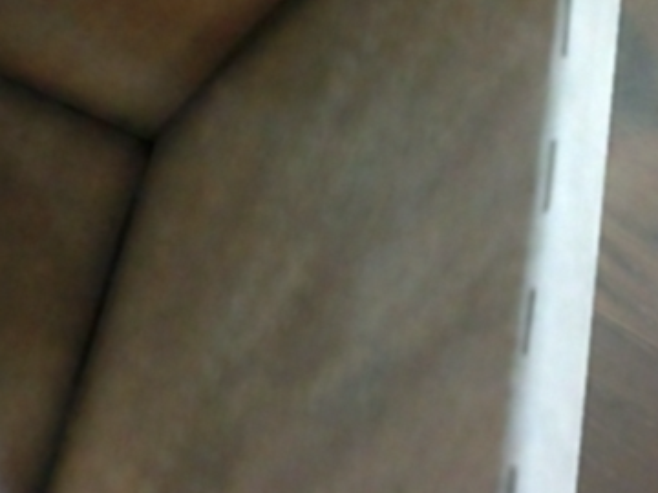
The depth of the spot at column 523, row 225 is 0.06 metres.
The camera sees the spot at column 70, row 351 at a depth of 0.14 metres.
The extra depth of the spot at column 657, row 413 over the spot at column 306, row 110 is 0.10 metres.
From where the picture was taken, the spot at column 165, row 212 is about 0.13 metres away.
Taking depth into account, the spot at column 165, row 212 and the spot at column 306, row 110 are 0.04 metres apart.
